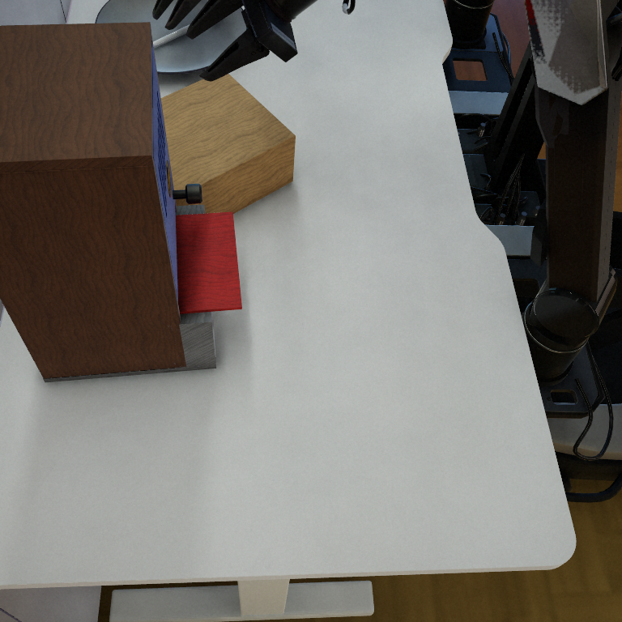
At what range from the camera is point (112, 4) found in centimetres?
107.2

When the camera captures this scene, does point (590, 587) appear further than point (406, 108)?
Yes

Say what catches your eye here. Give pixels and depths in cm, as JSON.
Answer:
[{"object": "closet", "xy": [84, 317], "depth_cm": 65.5}]

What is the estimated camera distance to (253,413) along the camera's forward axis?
744 mm

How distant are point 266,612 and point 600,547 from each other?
0.696m

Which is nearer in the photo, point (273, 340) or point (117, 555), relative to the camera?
point (117, 555)

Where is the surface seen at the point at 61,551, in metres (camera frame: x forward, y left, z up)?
(0.656, 0.231, -0.223)

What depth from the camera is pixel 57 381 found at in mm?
749

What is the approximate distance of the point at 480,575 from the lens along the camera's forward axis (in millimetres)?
1405

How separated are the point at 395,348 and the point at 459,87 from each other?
59.9 centimetres

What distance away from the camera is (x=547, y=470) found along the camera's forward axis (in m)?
0.730

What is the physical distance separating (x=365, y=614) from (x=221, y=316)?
797 millimetres

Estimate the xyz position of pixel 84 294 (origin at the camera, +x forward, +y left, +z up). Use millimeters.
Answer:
(625, 200, 15)

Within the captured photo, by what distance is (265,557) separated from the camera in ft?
2.180

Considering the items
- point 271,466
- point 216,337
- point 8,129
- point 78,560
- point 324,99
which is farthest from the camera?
point 324,99

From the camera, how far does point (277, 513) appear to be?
0.688 meters

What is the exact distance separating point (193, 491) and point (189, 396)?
0.103m

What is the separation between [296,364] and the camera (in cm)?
77.9
